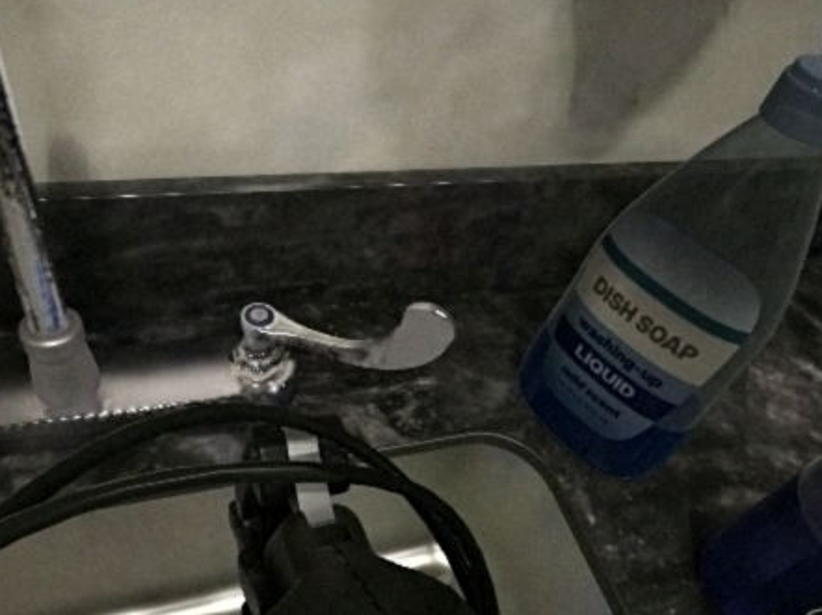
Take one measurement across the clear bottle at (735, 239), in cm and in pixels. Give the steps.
Actual size ~ 7.3 cm
Endpoints: (664, 178), (793, 288)
Size in the image = sqrt((793 - 664)**2 + (288 - 178)**2) = 170 px
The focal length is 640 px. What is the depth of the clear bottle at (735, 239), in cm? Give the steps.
Distance = focal length * actual size / size in the image = 640 * 7.3 / 170 = 27.5 cm
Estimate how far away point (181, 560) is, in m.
0.416
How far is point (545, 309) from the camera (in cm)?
48.2
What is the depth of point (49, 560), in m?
0.367
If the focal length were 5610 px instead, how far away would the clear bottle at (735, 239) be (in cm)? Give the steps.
Distance = focal length * actual size / size in the image = 5610 * 7.3 / 170 = 240.9 cm
